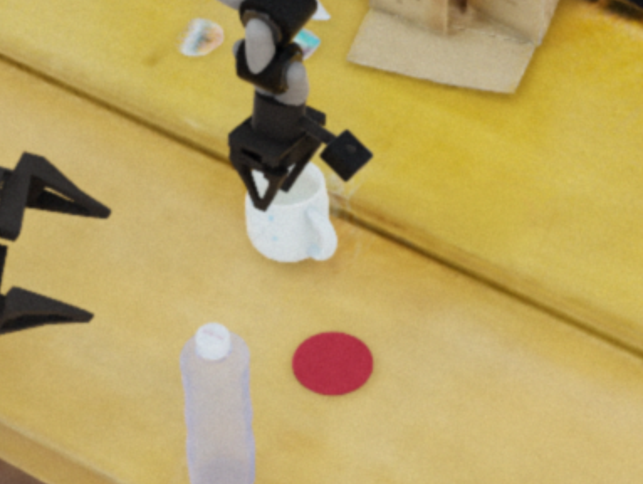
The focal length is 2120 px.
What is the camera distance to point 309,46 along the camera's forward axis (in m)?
2.613

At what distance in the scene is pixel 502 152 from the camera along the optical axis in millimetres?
2491

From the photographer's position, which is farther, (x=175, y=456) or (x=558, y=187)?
(x=558, y=187)

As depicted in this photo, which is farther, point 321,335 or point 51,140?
point 51,140

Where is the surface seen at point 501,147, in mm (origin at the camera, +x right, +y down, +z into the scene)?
(211, -111, 2497)

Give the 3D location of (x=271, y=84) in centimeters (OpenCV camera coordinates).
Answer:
(-5.2, -16.1, 218.9)

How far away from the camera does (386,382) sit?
2321mm

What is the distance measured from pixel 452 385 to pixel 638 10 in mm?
618

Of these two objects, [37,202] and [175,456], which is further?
[175,456]

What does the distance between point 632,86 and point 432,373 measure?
0.482 meters

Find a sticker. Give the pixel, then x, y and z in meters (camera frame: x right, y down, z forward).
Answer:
[198, 37], at (-0.150, -0.250, 2.624)

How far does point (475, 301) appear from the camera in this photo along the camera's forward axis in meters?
2.401

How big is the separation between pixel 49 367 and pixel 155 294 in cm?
15.3

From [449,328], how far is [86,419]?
416mm

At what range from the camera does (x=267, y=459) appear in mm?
2249

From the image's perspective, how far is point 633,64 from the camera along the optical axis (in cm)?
259.5

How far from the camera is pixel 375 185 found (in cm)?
245.4

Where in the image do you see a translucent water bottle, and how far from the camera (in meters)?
(215, 415), 2.099 meters

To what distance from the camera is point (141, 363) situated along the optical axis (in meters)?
2.340

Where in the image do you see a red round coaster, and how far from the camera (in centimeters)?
(333, 350), 234.7 centimeters
